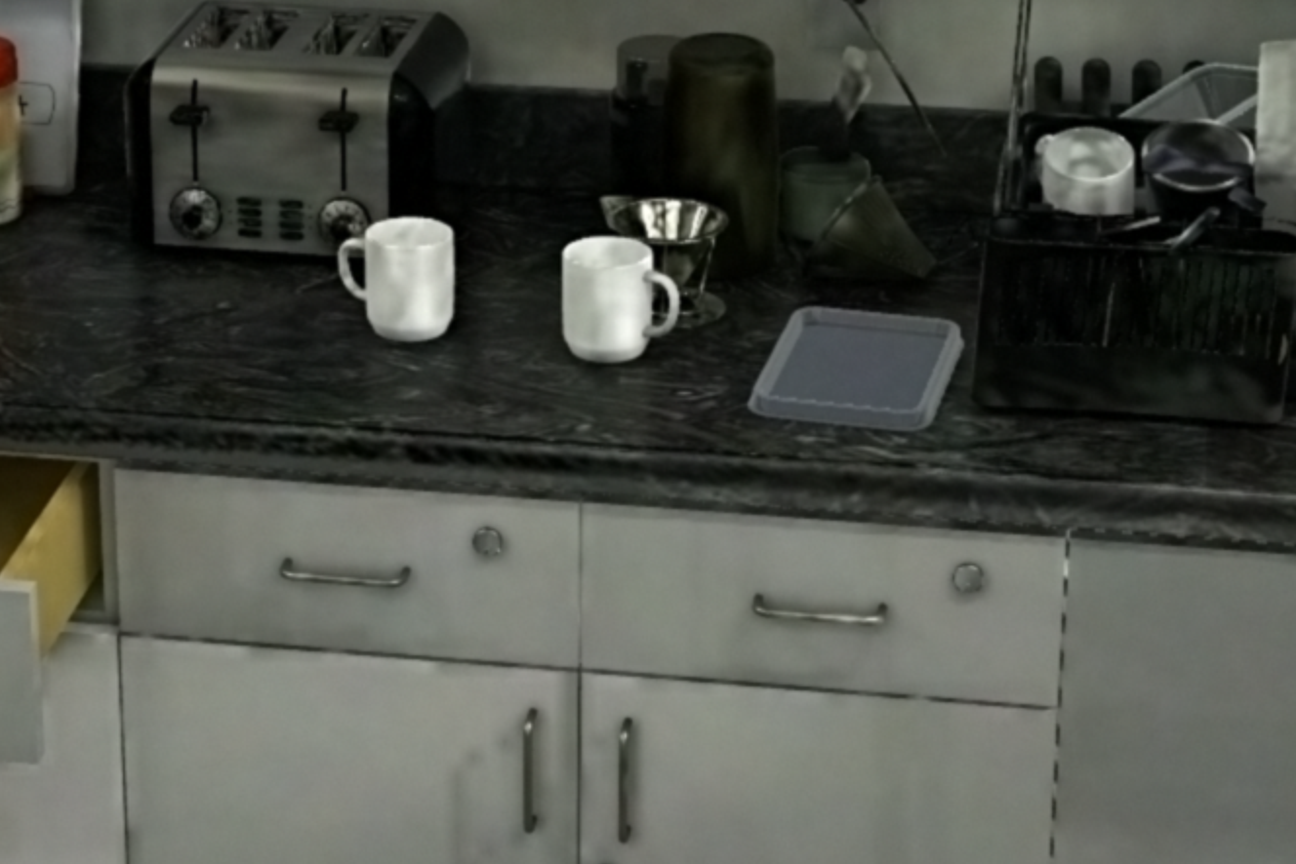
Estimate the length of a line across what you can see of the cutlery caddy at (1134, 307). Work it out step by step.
Actual size ~ 25.3 cm
Opposite edges: (979, 297), (1294, 318)
Size in pixels = sqrt((1294 - 979)**2 + (318 - 297)**2) = 316 px
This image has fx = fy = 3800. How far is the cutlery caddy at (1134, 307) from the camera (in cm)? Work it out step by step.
Depth = focal length * actual size / size in pixels = 3800 * 25.3 / 316 = 304.2 cm
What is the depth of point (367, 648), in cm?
322.4
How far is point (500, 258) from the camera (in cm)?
351.7
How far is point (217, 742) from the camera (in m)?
3.280
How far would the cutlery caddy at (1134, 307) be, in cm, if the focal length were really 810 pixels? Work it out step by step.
Depth = focal length * actual size / size in pixels = 810 * 25.3 / 316 = 64.9 cm
